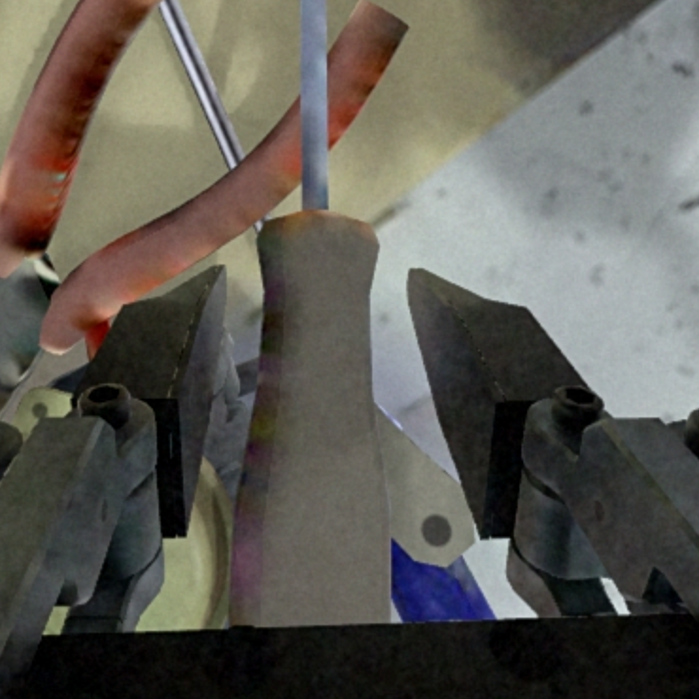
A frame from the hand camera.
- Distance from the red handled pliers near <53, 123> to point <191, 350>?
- 9.9 cm
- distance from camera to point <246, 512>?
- 12.0 cm
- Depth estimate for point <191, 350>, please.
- 8.9 cm
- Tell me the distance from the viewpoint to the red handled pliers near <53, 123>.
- 15.3 cm
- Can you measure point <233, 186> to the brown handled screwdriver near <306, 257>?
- 5.0 cm
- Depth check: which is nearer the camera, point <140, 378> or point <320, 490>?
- point <140, 378>
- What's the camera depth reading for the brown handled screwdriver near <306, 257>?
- 12.0 cm
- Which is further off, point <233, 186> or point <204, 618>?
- point <233, 186>
